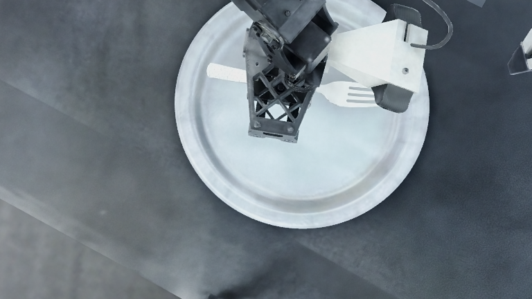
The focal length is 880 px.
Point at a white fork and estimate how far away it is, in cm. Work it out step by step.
Position in the image: (333, 88)
Endpoints: (347, 81), (347, 107)
Size in the image = 107 - 81 = 26 px
Real size ≈ 2.7 cm
Depth = focal length * real size / size in the image = 880 * 2.7 / 26 = 91.4 cm
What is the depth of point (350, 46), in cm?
73.7
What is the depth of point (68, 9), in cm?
95.8
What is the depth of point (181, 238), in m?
0.912
